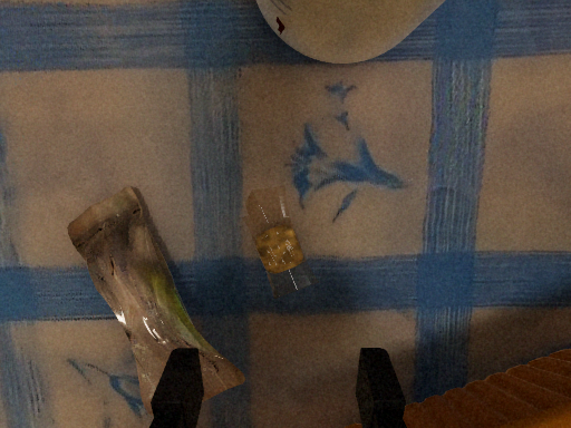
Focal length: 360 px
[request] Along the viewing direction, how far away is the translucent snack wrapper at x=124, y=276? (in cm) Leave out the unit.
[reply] 15.6
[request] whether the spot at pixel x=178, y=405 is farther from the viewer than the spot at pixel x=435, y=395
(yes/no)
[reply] No
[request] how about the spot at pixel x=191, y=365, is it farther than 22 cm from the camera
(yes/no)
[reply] No
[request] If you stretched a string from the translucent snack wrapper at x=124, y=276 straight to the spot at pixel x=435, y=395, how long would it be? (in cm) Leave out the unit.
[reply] 16.6
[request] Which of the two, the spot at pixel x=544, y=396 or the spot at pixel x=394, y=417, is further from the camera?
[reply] spot at pixel x=544, y=396
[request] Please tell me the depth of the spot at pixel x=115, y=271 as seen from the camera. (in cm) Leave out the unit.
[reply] 15.6
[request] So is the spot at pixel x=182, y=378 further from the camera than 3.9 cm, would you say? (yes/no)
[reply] Yes
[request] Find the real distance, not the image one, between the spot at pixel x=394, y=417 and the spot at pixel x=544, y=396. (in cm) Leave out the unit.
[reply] 10.8
